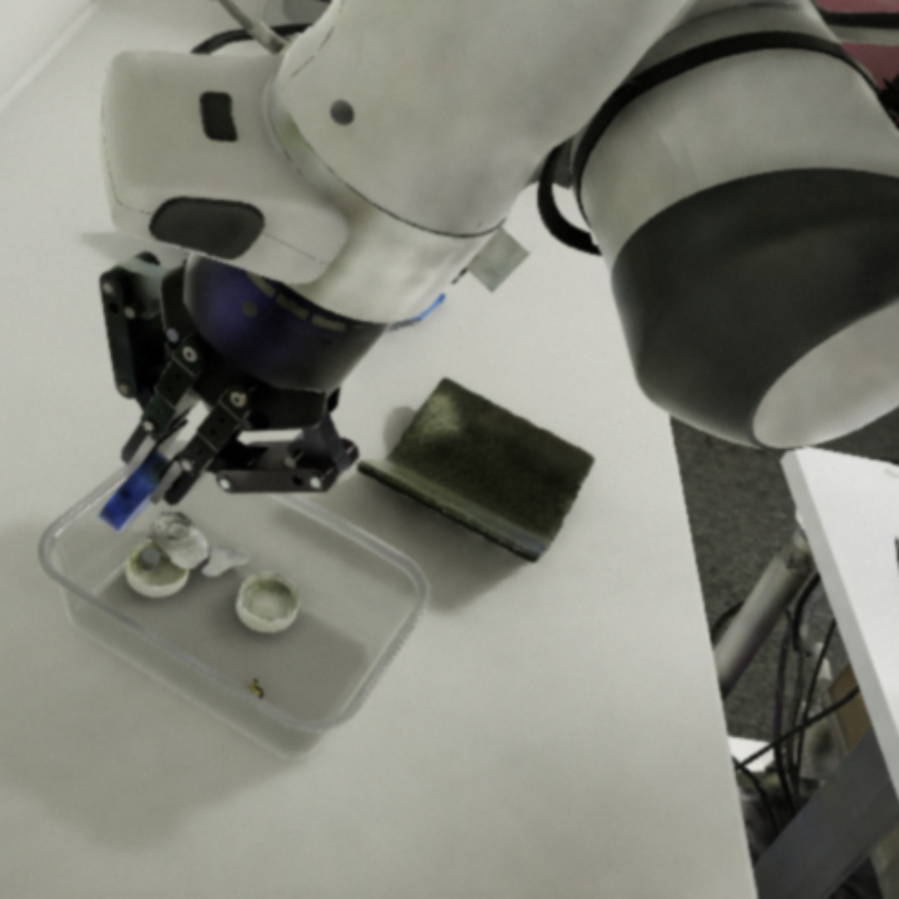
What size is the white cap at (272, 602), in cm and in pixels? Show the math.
Actual size: about 3.2 cm
Edge pixels: (237, 602), (299, 602)
Size in pixels = 299 - 237 = 62 px
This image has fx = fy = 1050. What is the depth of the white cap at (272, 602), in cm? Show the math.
Distance from the camera = focal length * actual size / size in pixels = 1050 * 3.2 / 62 = 54.2 cm
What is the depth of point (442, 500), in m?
0.608
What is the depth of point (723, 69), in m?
0.303
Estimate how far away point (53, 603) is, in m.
0.530
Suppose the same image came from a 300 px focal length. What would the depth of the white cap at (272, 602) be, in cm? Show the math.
Distance from the camera = focal length * actual size / size in pixels = 300 * 3.2 / 62 = 15.5 cm
